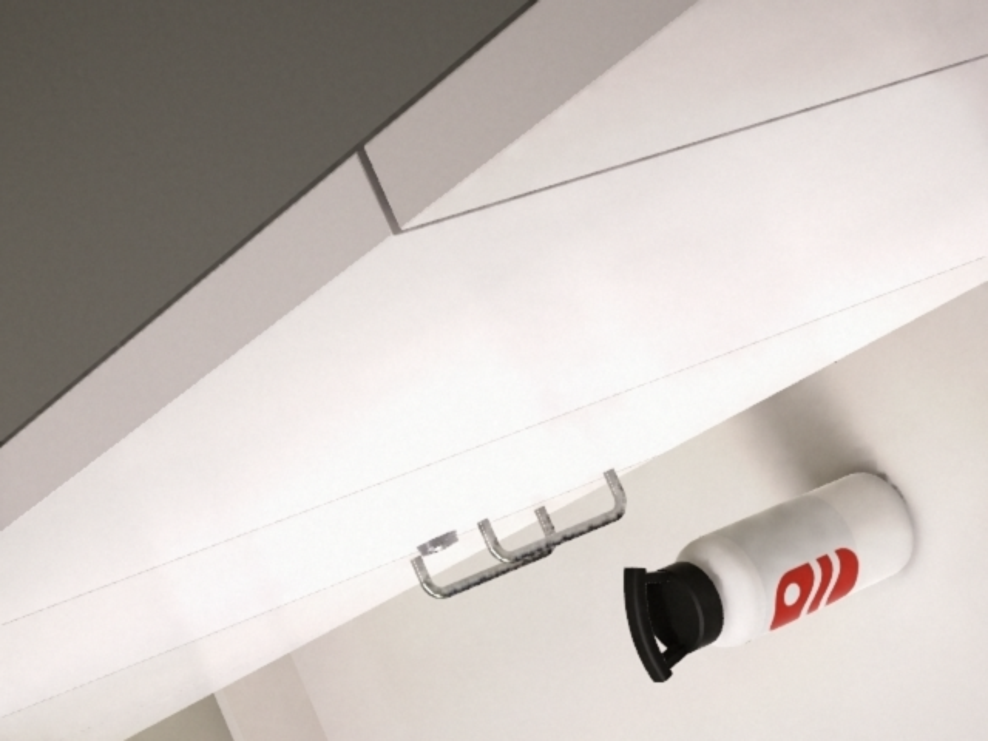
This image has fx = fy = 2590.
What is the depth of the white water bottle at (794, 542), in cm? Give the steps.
True span ≈ 9.0 cm
Endpoints: (777, 504), (822, 606)
Apparent span = √((822 − 777)² + (606 − 504)²) = 111 px
Depth = focal length × true span ÷ apparent span = 2590 × 9.0 ÷ 111 = 210.0 cm
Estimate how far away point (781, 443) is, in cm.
224.5
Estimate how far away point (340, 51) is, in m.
0.52
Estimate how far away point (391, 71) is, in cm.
50.5
